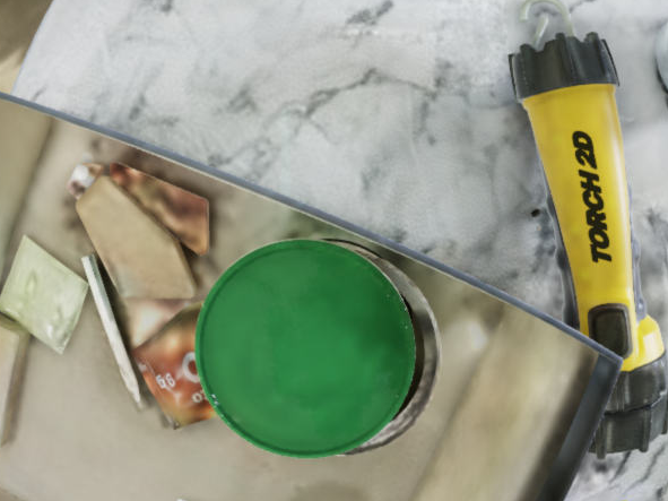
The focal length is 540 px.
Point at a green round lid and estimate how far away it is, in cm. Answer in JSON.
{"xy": [278, 357], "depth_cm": 20.6}
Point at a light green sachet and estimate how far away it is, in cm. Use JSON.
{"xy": [27, 300], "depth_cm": 26.4}
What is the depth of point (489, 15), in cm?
25.8
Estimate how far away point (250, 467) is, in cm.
28.6
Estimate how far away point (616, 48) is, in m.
0.261
